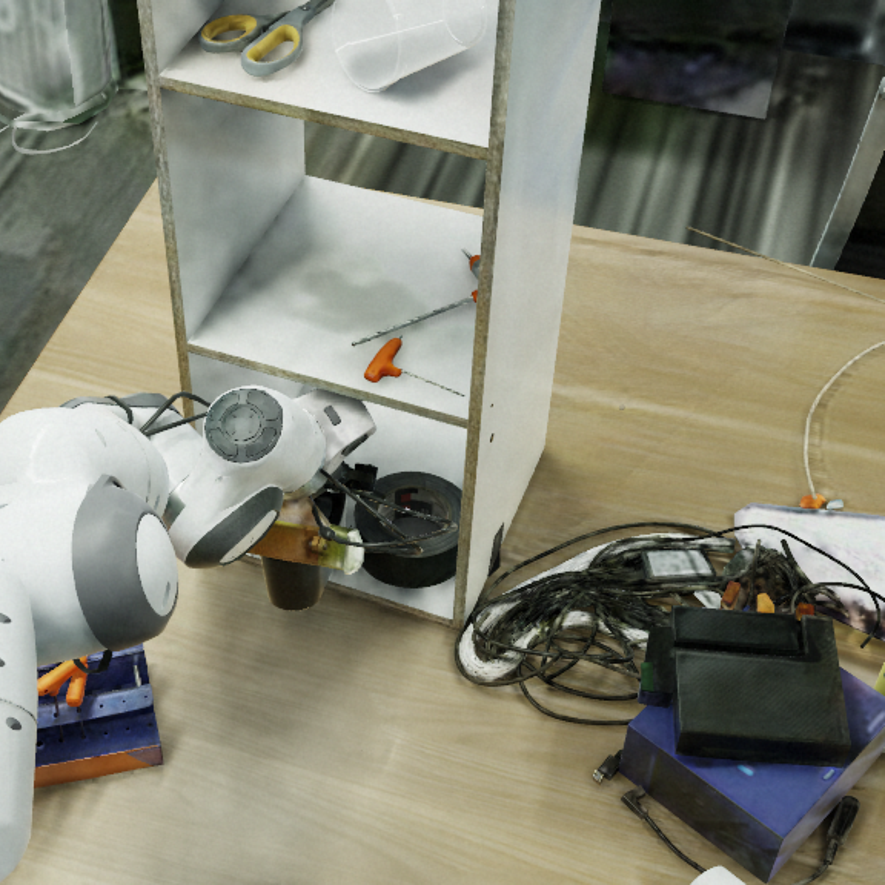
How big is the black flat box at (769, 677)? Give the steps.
Real size ≈ 18.3 cm
Edge pixels: (640, 669), (841, 683)
Size in pixels = √((841 - 640)² + (683 - 669)²) = 201 px
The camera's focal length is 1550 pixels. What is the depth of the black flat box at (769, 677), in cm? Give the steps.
Depth = focal length × real size / size in pixels = 1550 × 18.3 / 201 = 141.1 cm
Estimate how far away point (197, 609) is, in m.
1.67
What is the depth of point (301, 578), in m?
1.57
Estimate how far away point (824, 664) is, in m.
1.46
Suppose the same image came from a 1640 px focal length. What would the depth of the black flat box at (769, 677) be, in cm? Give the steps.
Depth = focal length × real size / size in pixels = 1640 × 18.3 / 201 = 149.3 cm
